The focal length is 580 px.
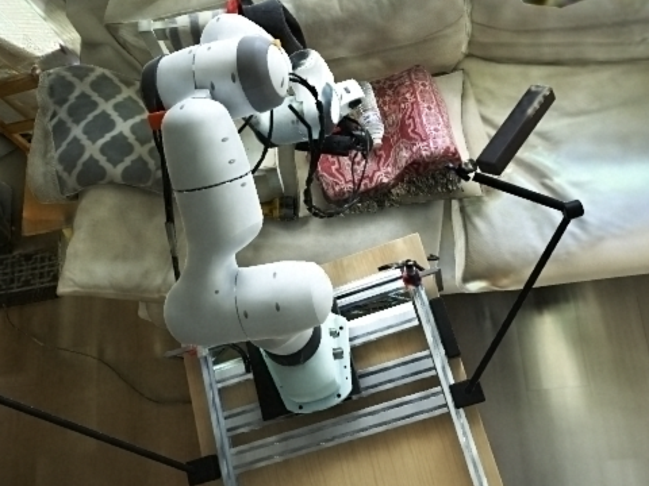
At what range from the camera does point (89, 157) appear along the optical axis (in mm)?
1589

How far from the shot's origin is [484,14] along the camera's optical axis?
1.604 m

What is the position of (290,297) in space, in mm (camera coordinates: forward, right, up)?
(815, -48, -77)

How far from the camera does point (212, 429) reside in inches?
48.34

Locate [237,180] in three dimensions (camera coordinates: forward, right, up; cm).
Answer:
(78.4, -11.6, 8.3)

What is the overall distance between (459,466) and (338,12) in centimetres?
113.1

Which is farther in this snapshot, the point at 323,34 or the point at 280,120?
the point at 323,34

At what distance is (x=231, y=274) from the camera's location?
851 millimetres

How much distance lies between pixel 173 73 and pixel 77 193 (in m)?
0.965

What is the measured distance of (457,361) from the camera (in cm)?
115.9

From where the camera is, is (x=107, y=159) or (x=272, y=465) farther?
(x=107, y=159)

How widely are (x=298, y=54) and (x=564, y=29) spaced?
82.8 cm

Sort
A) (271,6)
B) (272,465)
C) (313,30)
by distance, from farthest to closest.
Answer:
(313,30)
(271,6)
(272,465)

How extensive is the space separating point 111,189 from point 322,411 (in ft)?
2.871

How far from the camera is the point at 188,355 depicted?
4.231 feet

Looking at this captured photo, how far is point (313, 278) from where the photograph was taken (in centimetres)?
82.6

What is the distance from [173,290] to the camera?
2.823 feet
